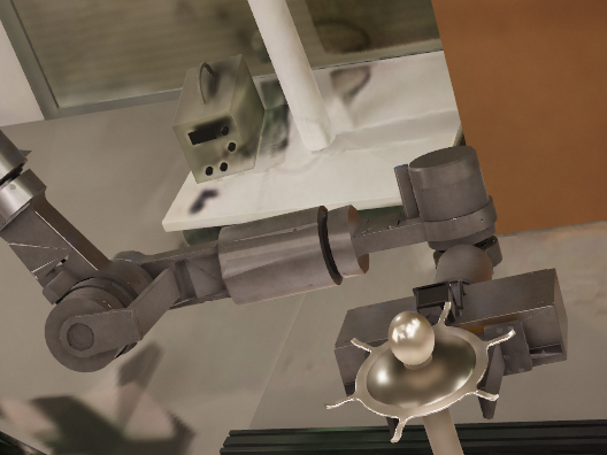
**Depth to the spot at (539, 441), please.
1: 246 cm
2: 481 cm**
1

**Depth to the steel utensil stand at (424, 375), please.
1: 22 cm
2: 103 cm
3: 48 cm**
2

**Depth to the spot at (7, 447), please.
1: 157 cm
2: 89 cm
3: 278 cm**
3

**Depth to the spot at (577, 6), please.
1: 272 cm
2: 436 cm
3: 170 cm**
1

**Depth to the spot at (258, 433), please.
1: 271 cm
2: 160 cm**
1

